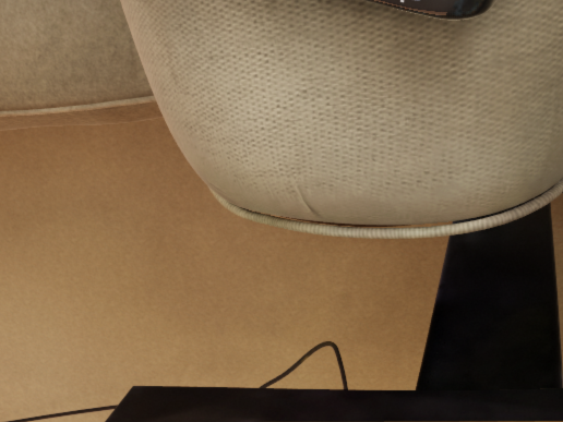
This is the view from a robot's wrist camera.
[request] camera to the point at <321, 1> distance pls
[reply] The point at <321, 1> sits about 1.2 feet away.
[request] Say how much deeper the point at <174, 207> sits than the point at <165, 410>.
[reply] The point at <174, 207> sits 2.5 feet further back.
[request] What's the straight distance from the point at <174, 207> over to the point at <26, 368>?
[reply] Around 1.6 feet, point to point.
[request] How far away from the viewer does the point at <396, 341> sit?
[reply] Roughly 4.1 feet.
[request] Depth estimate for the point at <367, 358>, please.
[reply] Close to 4.2 feet.
